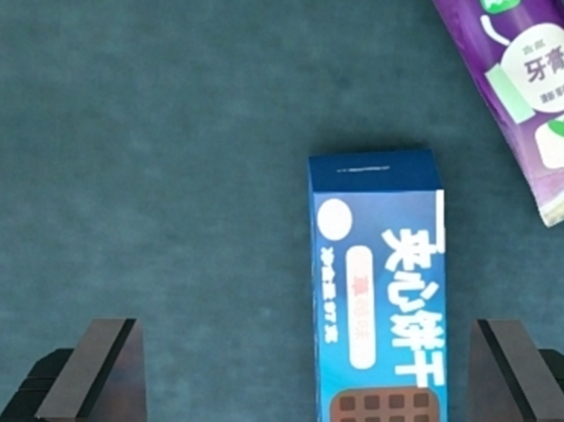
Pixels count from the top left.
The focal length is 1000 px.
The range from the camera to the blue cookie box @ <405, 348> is 0.383 m.
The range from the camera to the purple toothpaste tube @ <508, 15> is 0.360 m.
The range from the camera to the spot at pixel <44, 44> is 0.390 m.
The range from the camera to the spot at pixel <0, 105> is 0.398 m.
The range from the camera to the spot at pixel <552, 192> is 0.401 m.
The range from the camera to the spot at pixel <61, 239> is 0.416 m.
